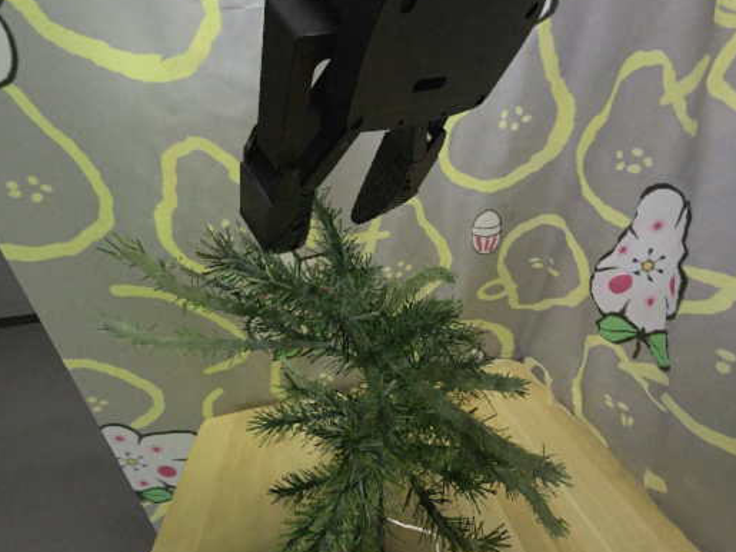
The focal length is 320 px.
distance from camera to the small green artificial tree near (x=362, y=529) (centimeters)	21
estimated depth of the spot at (x=82, y=484) (centimeters)	132
direct distance the small green artificial tree near (x=362, y=529)–the spot at (x=306, y=79) (centimeters)	25
depth reading for the spot at (x=306, y=79) (centimeters)	10
the spot at (x=283, y=96) z distance from camera (centimeters)	11
the spot at (x=486, y=464) minus the spot at (x=412, y=132) depth (centimeters)	3
the spot at (x=458, y=544) vs the spot at (x=295, y=123) farther	spot at (x=458, y=544)
